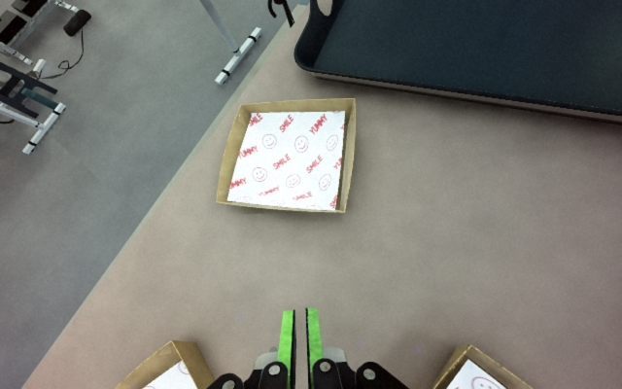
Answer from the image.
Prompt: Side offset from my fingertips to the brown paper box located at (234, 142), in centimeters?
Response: Left by 8.0 centimeters.

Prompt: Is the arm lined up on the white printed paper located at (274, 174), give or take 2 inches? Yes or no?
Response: No.

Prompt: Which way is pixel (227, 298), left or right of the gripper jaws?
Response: Left.

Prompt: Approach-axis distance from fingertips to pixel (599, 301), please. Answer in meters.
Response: 0.017 meters.

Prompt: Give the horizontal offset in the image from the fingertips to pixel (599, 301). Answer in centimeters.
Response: Right by 23.1 centimeters.

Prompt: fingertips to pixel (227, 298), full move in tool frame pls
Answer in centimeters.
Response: Left by 8.0 centimeters, down by 3.8 centimeters and forward by 9.9 centimeters.

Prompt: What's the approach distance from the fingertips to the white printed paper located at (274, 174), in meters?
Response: 0.138 meters.

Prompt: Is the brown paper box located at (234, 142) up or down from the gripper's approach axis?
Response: Up.

